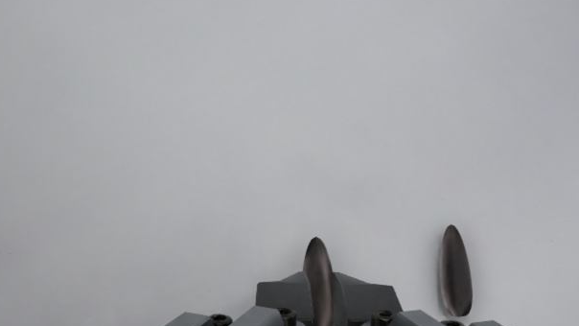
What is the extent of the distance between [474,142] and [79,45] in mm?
139

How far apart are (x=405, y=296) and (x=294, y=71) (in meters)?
0.084

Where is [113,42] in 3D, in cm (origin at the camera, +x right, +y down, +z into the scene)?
(-6.1, -4.2, 28.1)

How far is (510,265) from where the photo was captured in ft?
0.857

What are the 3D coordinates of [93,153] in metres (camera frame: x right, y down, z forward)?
(-0.066, -0.003, 0.271)

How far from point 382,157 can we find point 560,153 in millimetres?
58

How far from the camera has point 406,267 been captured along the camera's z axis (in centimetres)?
26.1

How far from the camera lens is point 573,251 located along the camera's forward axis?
26.2cm

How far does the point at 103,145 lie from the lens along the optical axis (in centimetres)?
27.2

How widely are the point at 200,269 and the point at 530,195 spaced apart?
10.9cm

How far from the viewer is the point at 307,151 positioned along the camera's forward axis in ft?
0.889

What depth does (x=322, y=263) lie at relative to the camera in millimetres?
228

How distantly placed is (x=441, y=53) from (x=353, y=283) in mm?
110

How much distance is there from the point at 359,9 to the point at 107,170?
0.337 ft

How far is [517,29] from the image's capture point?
282mm

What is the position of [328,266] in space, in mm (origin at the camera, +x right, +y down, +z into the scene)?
(11, 29, 229)

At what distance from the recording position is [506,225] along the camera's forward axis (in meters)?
0.264

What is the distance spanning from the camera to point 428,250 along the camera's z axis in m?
0.262
